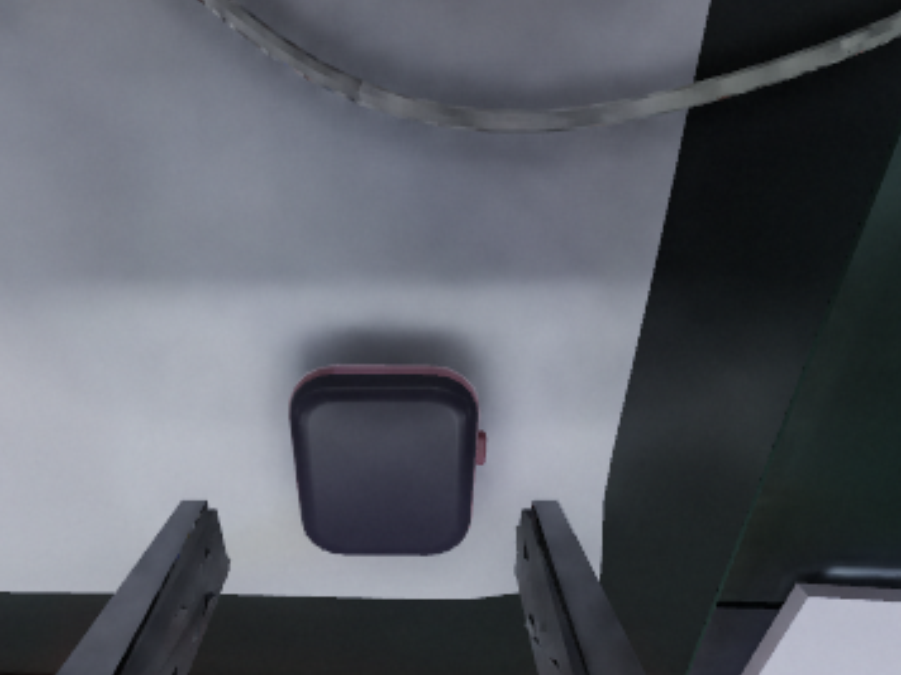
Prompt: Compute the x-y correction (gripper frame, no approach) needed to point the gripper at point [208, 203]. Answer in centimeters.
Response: left by 3, up by 5

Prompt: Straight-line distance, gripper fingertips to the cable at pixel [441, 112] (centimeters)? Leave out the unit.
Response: 7

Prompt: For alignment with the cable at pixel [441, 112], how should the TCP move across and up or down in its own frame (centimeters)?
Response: right by 1, up by 7

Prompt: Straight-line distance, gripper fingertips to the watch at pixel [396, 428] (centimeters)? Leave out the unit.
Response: 2

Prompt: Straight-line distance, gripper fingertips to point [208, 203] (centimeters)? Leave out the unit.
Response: 7

